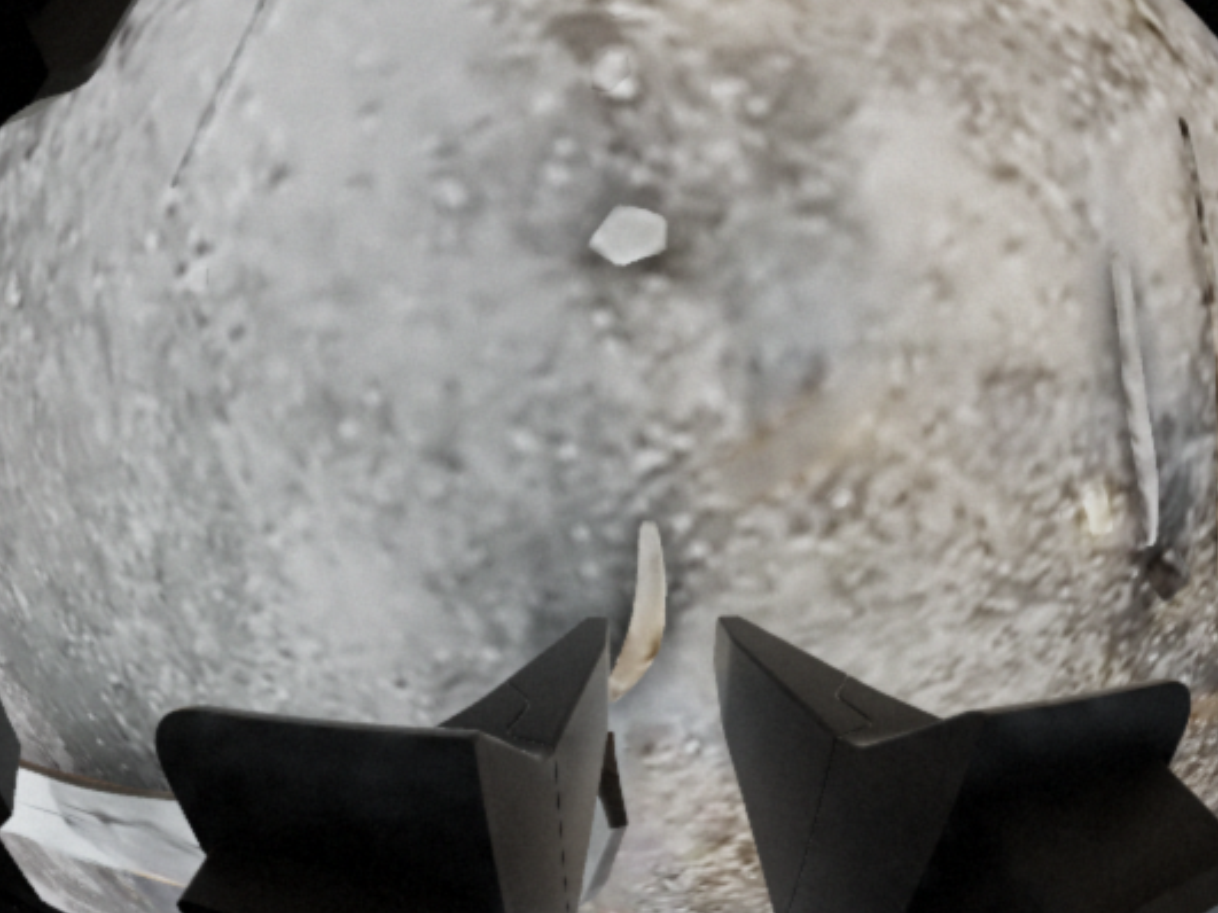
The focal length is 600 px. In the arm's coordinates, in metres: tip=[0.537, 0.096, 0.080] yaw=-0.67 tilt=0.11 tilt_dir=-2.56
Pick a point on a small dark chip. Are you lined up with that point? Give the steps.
Small dark chip: pixel (1164, 576)
Going straight down, the gripper lands at: (658, 586)
Gap right in the picture ≈ 0.149 m
Gap up in the picture ≈ 0.003 m
Picture right, in the arm's axes = (cos(yaw), sin(yaw)) = (cos(-0.67), sin(-0.67)) = (0.784, -0.621)
Picture up, in the arm's axes = (-sin(yaw), cos(yaw)) = (0.621, 0.784)
Move = gap right × picture right + gap up × picture up = 0.149 × (0.784, -0.621) + 0.003 × (0.621, 0.784) = (0.119, -0.090) m
Goal = tip + move = (0.537, 0.096) + (0.119, -0.090) = (0.656, 0.006) m
Distance to move = √(0.119² + (-0.090)²) = 0.149 m
Lined up (within 0.02 m)? 0.149 ≥ 0.02, so no
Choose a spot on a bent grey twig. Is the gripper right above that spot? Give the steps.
Bent grey twig: pixel (1141, 437)
Going straight down, the gripper lands at: (658, 586)
Gap right in the picture ≈ 0.124 m
Gap up in the picture ≈ 0.041 m
Picture right, in the arm's axes = (cos(yaw), sin(yaw)) = (cos(-0.67), sin(-0.67)) = (0.784, -0.621)
Picture up, in the arm's axes = (-sin(yaw), cos(yaw)) = (0.621, 0.784)
Move = gap right × picture right + gap up × picture up = 0.124 × (0.784, -0.621) + 0.041 × (0.621, 0.784) = (0.123, -0.045) m
Goal = tip + move = (0.537, 0.096) + (0.123, -0.045) = (0.660, 0.051) m
Distance to move = √(0.123² + (-0.045)²) = 0.131 m
Lined up (within 0.02 m)? 0.131 ≥ 0.02, so no
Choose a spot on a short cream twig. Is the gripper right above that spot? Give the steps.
Short cream twig: pixel (638, 631)
Going straight down, the gripper lands at: (658, 586)
Gap right in the picture ≈ -0.003 m
Gap up in the picture ≈ -0.010 m
Picture right, in the arm's axes = (cos(yaw), sin(yaw)) = (cos(-0.67), sin(-0.67)) = (0.784, -0.621)
Picture up, in the arm's axes = (-sin(yaw), cos(yaw)) = (0.621, 0.784)
Move = gap right × picture right + gap up × picture up = -0.003 × (0.784, -0.621) + (-0.010) × (0.621, 0.784) = (-0.009, -0.006) m
Goal = tip + move = (0.537, 0.096) + (-0.009, -0.006) = (0.528, 0.090) m
Distance to move = √((-0.009)² + (-0.006)²) = 0.011 m
Lined up (within 0.02 m)? 0.011 < 0.02, so yes
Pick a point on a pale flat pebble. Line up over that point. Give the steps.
Pale flat pebble: pixel (643, 237)
Going straight down, the gripper lands at: (658, 586)
Gap right in the picture ≈ -0.003 m
Gap up in the picture ≈ 0.073 m
Picture right, in the arm's axes = (cos(yaw), sin(yaw)) = (cos(-0.67), sin(-0.67)) = (0.784, -0.621)
Picture up, in the arm's axes = (-sin(yaw), cos(yaw)) = (0.621, 0.784)
Move = gap right × picture right + gap up × picture up = -0.003 × (0.784, -0.621) + 0.073 × (0.621, 0.784) = (0.043, 0.059) m
Goal = tip + move = (0.537, 0.096) + (0.043, 0.059) = (0.580, 0.155) m
Distance to move = √(0.043² + 0.059²) = 0.073 m
Lined up already (within 0.02 m)? 0.073 ≥ 0.02, so no
